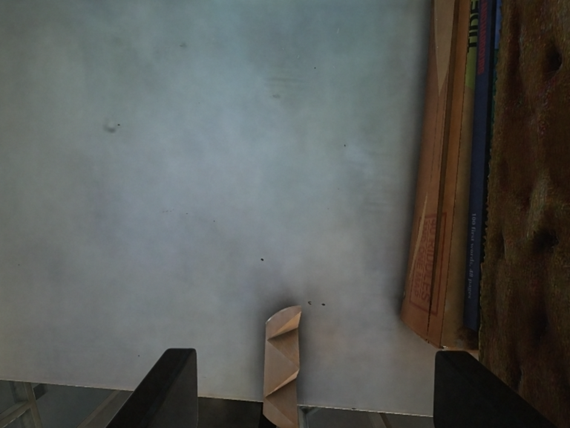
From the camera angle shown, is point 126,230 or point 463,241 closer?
point 463,241

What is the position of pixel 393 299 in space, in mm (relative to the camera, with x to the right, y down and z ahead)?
(77, 60, 200)

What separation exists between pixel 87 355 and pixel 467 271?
0.25 meters

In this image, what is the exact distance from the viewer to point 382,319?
0.20 meters

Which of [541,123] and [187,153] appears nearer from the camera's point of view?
[541,123]

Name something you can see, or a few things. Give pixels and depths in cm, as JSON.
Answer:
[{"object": "orange brown game box", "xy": [426, 240], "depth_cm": 17.7}]

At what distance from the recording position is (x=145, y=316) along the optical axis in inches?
7.90

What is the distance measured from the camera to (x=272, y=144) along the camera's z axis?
8.09 inches

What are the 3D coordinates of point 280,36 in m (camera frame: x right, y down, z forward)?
(-0.004, -0.131, 0.209)

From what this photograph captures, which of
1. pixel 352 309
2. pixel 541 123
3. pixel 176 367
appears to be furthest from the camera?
pixel 352 309

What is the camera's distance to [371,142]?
20.5cm

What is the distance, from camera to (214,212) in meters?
0.20

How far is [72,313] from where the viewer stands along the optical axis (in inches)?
7.92

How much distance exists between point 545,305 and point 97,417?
3.061 ft

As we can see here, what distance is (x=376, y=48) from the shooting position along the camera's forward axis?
0.683 ft

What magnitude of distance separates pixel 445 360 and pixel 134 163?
0.21 m

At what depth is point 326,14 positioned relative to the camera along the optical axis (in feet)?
0.69

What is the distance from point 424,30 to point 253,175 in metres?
0.17
